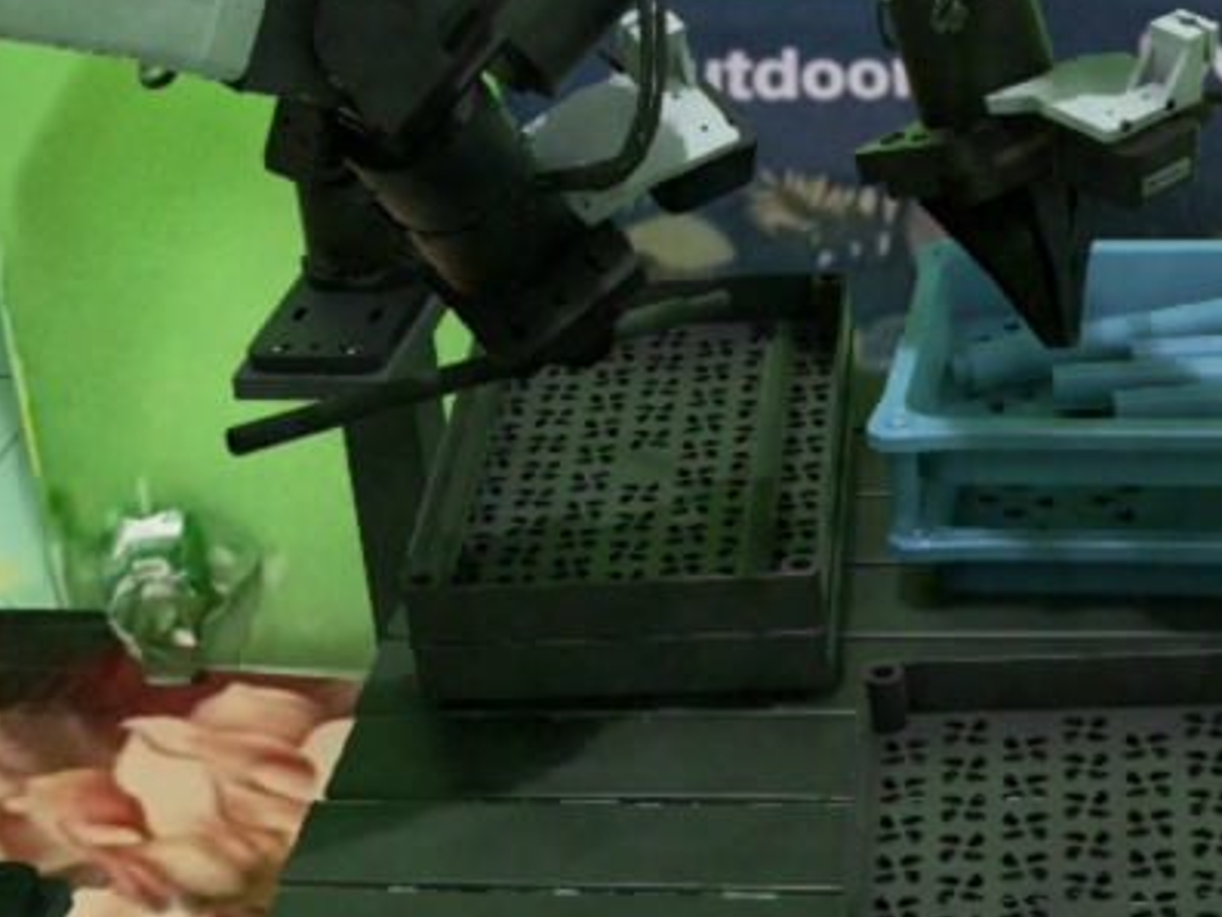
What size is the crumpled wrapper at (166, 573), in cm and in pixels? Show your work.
Physical span ≈ 9.7 cm
Opposite edges: (127, 630), (206, 517)
Apparent span = √((206 − 127)² + (630 − 517)²) = 138 px
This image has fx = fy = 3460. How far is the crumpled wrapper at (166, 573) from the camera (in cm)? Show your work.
Distance from the camera = focal length × physical span ÷ apparent span = 3460 × 9.7 ÷ 138 = 243.2 cm
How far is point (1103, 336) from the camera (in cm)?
149.7
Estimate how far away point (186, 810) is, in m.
2.25
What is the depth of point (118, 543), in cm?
241.2
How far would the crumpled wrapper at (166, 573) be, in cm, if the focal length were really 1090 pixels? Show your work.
Distance from the camera = focal length × physical span ÷ apparent span = 1090 × 9.7 ÷ 138 = 76.6 cm
